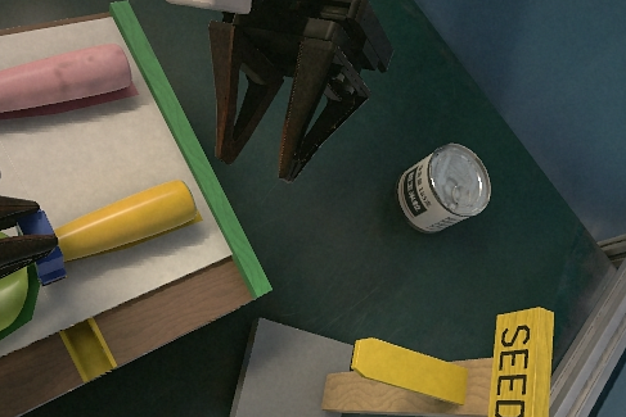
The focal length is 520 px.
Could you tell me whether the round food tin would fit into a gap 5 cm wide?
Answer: nope
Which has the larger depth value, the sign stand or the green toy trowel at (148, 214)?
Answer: sign stand
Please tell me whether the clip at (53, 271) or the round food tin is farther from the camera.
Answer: round food tin
